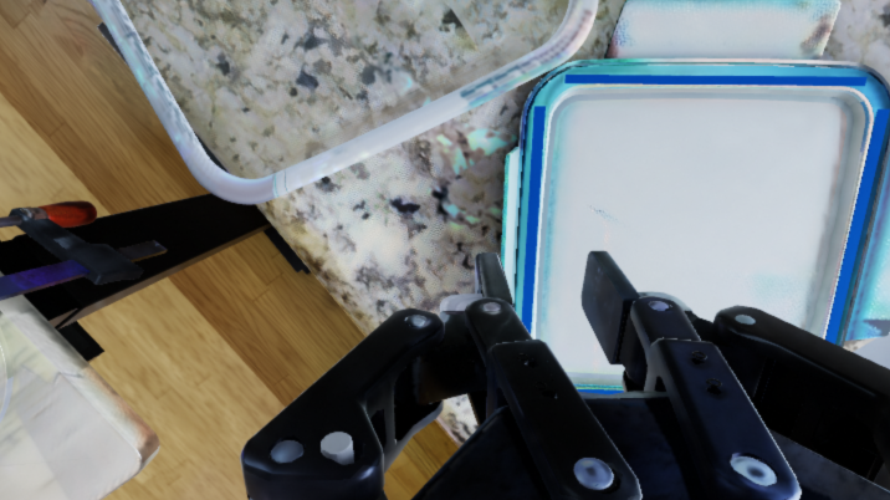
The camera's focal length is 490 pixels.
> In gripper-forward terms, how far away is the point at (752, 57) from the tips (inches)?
3.8 inches
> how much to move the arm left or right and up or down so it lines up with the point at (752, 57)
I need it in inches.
right 4.3 inches, up 2.6 inches
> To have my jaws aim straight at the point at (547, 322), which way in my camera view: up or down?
down
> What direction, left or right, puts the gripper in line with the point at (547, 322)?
right
